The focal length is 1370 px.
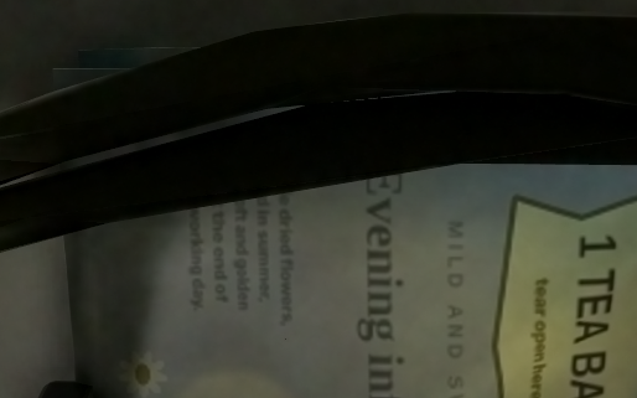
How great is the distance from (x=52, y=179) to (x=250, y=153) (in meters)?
0.014

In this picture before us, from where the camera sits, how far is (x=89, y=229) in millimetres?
163

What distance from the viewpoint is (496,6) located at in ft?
0.573

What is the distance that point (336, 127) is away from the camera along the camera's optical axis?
3.27 inches

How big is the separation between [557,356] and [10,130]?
0.313 ft

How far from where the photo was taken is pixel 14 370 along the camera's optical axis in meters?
0.180

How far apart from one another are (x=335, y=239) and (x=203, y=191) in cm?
7.8

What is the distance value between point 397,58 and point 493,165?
0.082m

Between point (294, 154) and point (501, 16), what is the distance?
0.016m

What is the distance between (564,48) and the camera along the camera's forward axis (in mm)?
74

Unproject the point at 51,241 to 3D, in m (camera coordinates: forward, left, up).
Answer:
(0.176, 0.034, -0.005)

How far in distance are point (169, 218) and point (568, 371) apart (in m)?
0.053

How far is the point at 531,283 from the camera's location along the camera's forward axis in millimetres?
162

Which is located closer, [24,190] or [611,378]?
[24,190]

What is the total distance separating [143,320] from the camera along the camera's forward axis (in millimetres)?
166

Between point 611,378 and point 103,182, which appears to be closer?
point 103,182

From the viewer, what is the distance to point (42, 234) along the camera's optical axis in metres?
0.092

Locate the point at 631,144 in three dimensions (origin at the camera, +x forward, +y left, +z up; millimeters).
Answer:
(76, -18, 3)

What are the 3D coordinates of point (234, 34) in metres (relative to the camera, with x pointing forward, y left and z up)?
(0.171, 0.010, 0.021)

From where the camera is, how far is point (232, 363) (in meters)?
0.168
